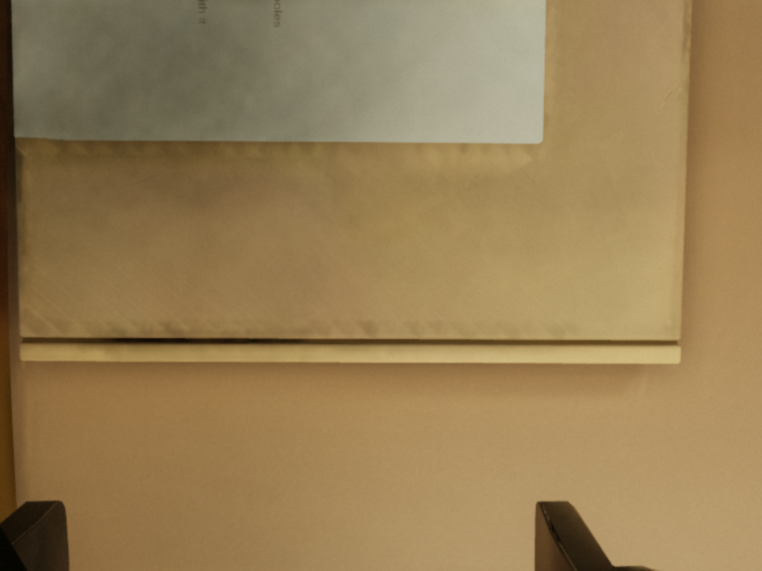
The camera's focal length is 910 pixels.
In the gripper's camera frame: up or down to point at point <724, 103>?
=> up
If we only count the gripper's forward direction, how far is point <140, 207> from the fingertips, in centimetres? Just the number.
=> 4.2
Up or down in the image to point at point <746, 19>?
=> up
Does point <140, 207> lie left or right of the jaws?
=> left
Where does point <724, 103> sit laterally compared with the fingertips, in centimetres?
=> right by 10.7
